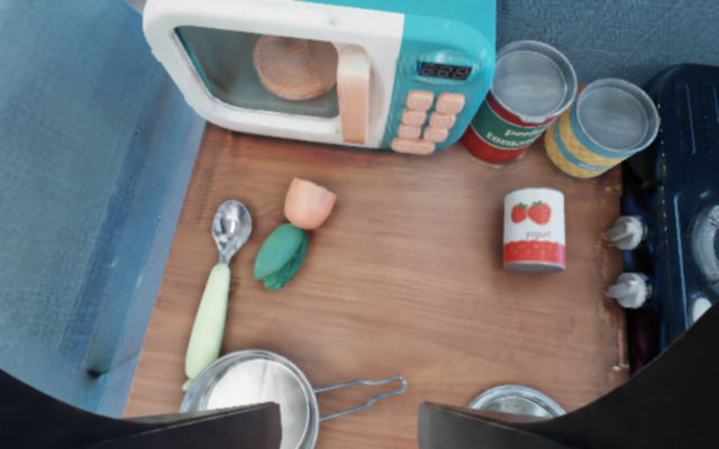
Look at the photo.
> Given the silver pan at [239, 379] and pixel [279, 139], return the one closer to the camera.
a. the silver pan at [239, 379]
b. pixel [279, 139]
a. the silver pan at [239, 379]
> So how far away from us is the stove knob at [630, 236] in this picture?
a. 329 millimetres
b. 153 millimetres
a. 329 millimetres
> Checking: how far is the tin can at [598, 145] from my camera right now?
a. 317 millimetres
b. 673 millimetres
a. 317 millimetres
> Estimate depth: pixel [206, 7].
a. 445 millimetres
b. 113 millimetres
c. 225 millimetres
c. 225 millimetres
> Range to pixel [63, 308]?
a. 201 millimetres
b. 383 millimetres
b. 383 millimetres
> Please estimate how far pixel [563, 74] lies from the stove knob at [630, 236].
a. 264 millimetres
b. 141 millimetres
b. 141 millimetres
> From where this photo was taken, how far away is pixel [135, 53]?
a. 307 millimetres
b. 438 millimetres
b. 438 millimetres
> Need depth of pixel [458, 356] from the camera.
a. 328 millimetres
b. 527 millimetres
a. 328 millimetres
